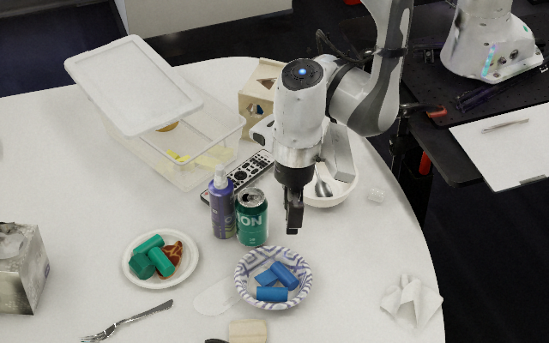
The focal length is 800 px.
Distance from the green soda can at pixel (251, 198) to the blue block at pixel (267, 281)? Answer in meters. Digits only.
0.16

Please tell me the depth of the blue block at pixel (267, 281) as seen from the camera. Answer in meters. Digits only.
1.54

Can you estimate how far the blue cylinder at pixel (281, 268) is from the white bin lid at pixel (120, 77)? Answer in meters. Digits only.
0.62

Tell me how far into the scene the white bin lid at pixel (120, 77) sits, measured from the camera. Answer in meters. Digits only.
1.84

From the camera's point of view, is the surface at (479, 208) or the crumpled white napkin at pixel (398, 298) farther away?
surface at (479, 208)

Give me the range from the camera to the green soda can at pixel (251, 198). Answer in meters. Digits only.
1.57

